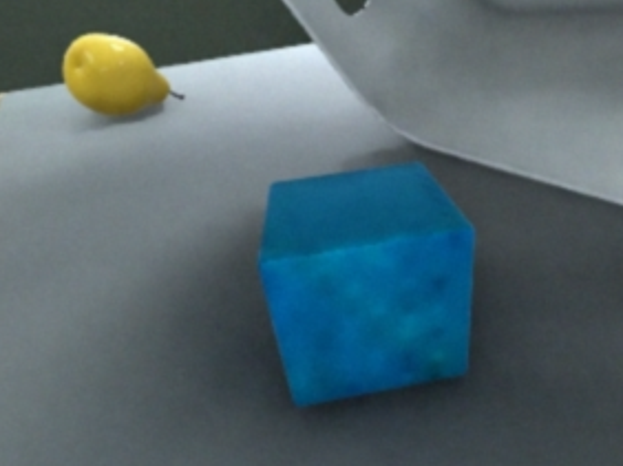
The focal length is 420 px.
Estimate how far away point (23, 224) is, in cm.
19.7
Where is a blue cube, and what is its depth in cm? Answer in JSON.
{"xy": [345, 270], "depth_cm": 7.8}
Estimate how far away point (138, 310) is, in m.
0.130
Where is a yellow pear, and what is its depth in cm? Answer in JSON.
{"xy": [107, 69], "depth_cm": 35.9}
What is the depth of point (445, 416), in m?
0.088
